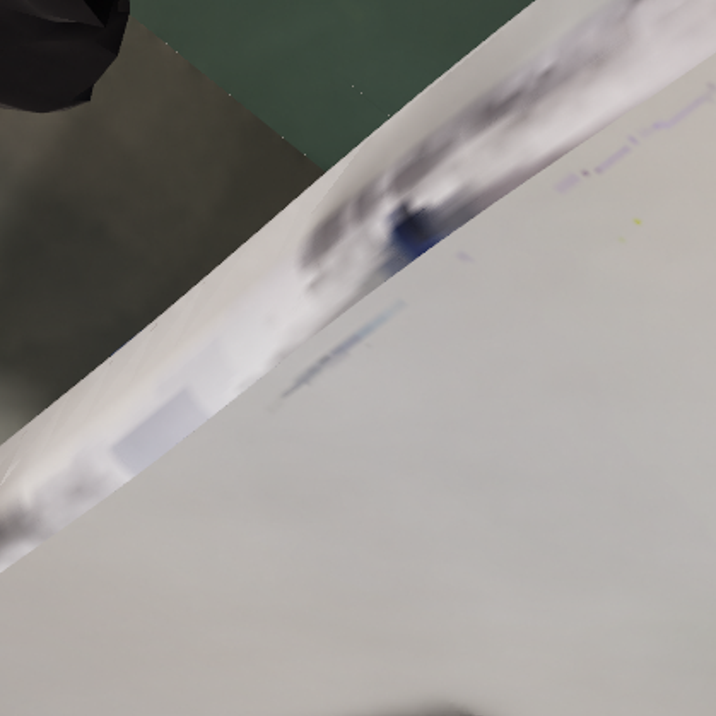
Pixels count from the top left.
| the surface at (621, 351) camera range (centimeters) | 41.5 |
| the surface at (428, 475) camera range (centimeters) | 46.1 |
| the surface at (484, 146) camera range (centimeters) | 39.1 |
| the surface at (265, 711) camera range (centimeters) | 55.4 |
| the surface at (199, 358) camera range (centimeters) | 46.3 |
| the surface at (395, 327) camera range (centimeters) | 42.9 |
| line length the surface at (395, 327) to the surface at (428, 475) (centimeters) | 4.6 |
